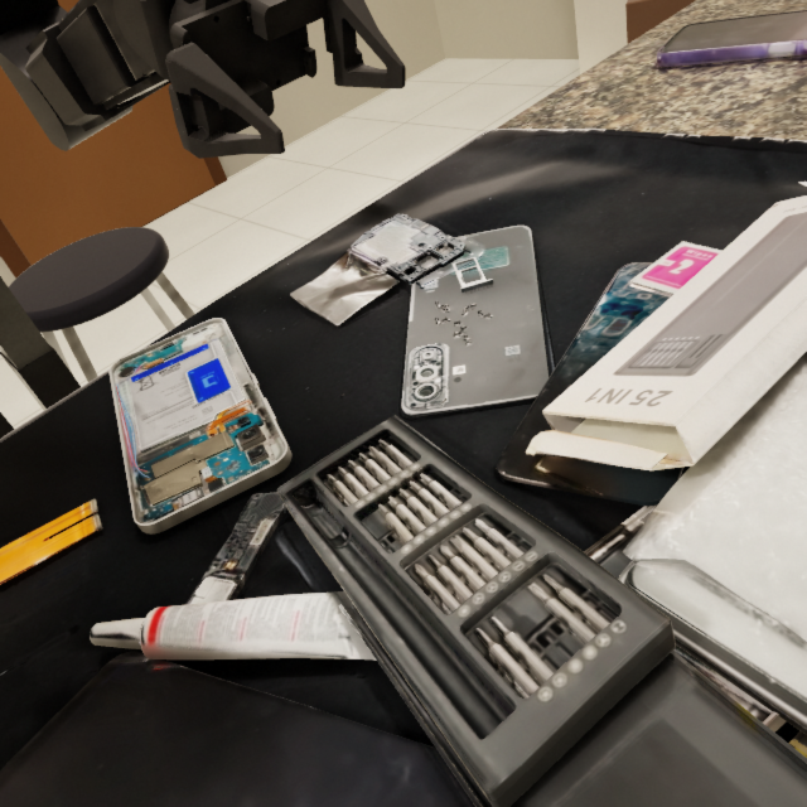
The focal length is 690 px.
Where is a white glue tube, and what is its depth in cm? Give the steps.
Position in the image: (307, 636)
Opposite edges: (259, 597), (259, 658)
Apparent span = 658 - 597 = 61 px
Actual span: about 2.2 cm
Distance from the camera = focal length * actual span / apparent span = 690 * 2.2 / 61 = 24.9 cm
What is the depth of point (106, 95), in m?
0.610
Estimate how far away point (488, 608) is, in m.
0.210
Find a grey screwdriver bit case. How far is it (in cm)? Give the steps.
Position in the image: (425, 651)
Opposite edges: (387, 652), (558, 533)
Apparent span = sqrt((558 - 387)^2 + (652 - 533)^2) = 208 px
Actual span: about 6.5 cm
Distance from the camera = focal length * actual span / apparent span = 690 * 6.5 / 208 = 21.6 cm
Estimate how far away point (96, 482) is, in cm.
35.8
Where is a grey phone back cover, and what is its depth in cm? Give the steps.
Position in the image: (450, 368)
Opposite edges: (408, 328), (540, 312)
Apparent span = sqrt((540 - 408)^2 + (328 - 312)^2) = 133 px
Actual span: about 7.2 cm
Distance from the camera = focal length * actual span / apparent span = 690 * 7.2 / 133 = 37.4 cm
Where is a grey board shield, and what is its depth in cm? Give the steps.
Position in the image: (361, 267)
Opposite edges: (302, 305), (440, 229)
Apparent span = sqrt((440 - 302)^2 + (305 - 229)^2) = 158 px
Actual span: about 10.2 cm
Distance from the camera = focal length * actual span / apparent span = 690 * 10.2 / 158 = 44.5 cm
